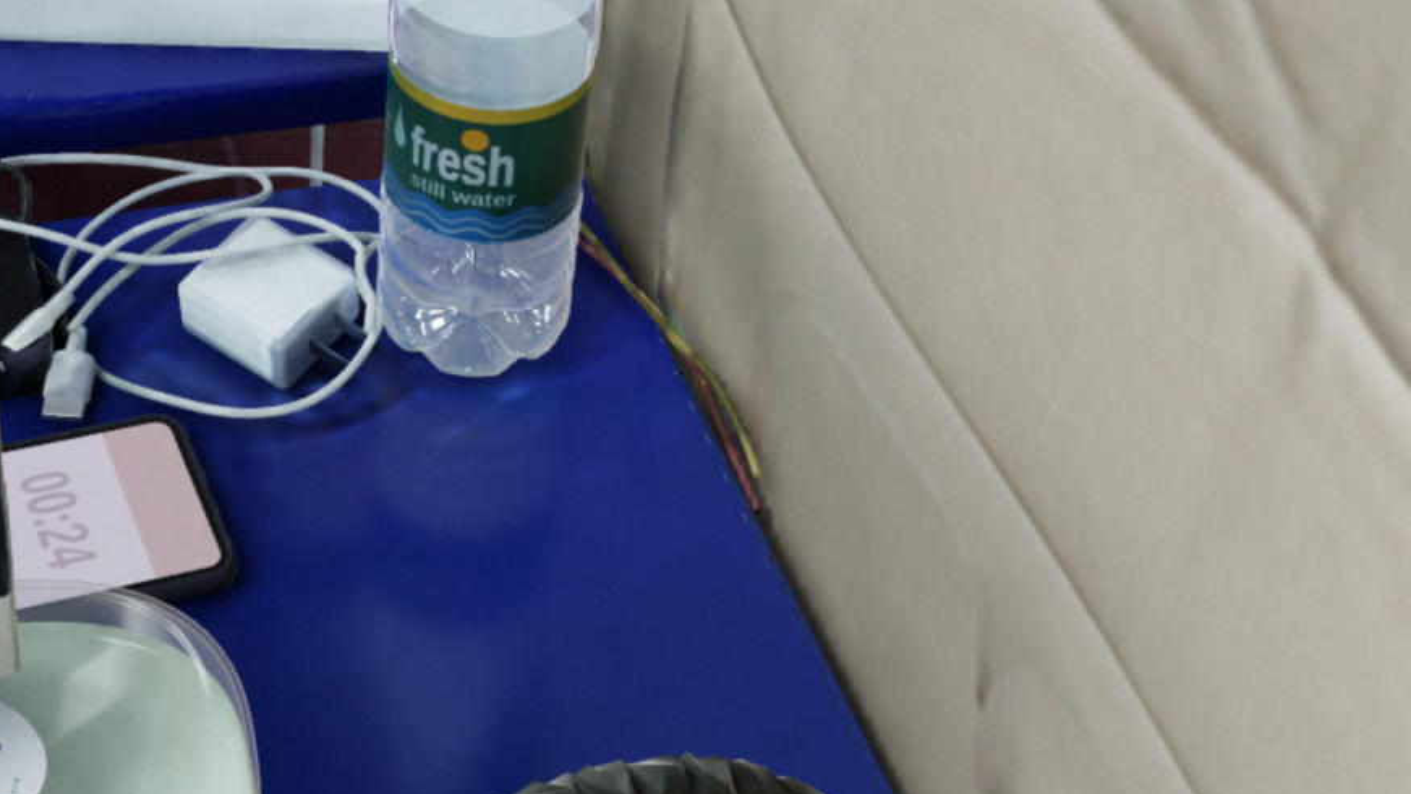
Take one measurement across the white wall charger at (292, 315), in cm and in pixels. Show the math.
True span ≈ 5.4 cm
Endpoints: (191, 332), (359, 305)
Apparent span = sqrt((359 - 191)^2 + (332 - 305)^2) = 170 px
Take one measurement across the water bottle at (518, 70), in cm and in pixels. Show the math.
True span ≈ 6.0 cm
Endpoints: (389, 61), (592, 76)
Apparent span = sqrt((592 - 389)^2 + (76 - 61)^2) = 204 px
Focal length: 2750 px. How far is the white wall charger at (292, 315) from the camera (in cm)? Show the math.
Distance from the camera = focal length * true span / apparent span = 2750 * 5.4 / 170 = 87.4 cm
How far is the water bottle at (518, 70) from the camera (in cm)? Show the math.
Distance from the camera = focal length * true span / apparent span = 2750 * 6.0 / 204 = 80.9 cm
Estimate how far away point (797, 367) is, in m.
0.809
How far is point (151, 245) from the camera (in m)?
0.916
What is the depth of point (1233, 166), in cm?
57.2
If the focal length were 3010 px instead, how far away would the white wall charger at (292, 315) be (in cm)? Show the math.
Distance from the camera = focal length * true span / apparent span = 3010 * 5.4 / 170 = 95.6 cm
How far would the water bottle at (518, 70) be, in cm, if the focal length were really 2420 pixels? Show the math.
Distance from the camera = focal length * true span / apparent span = 2420 * 6.0 / 204 = 71.2 cm
